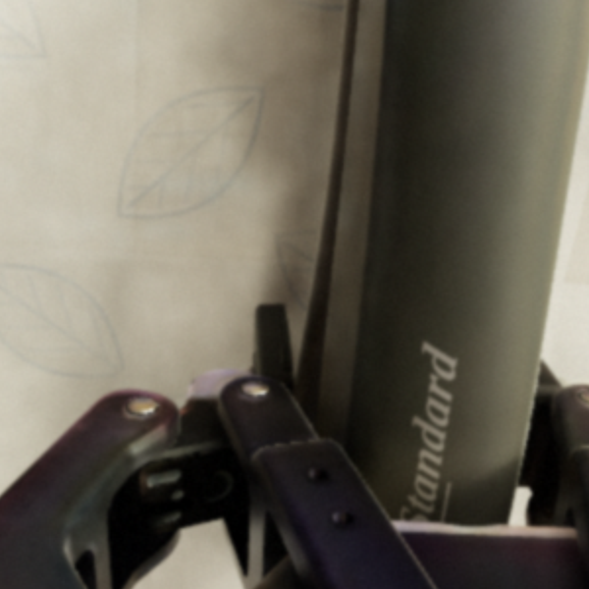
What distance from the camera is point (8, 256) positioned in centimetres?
16.2

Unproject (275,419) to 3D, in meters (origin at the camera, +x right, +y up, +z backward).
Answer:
(-0.003, -0.019, -0.116)

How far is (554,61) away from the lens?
102mm

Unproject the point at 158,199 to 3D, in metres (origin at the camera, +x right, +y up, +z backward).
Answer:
(-0.030, 0.020, -0.164)

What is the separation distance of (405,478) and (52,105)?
0.330 ft

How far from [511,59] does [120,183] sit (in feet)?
0.292

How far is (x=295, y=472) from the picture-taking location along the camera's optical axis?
0.318 feet

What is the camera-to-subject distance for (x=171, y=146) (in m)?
0.160

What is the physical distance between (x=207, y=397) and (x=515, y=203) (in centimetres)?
6.0

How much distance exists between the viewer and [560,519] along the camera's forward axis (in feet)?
0.361

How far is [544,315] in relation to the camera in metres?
0.114

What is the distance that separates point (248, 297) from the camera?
173 mm

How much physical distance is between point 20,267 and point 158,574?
0.082m

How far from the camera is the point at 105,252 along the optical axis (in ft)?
0.544

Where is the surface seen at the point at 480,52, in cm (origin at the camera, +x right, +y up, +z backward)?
(2.3, 3.0, -10.1)

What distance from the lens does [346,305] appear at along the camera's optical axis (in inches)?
4.79
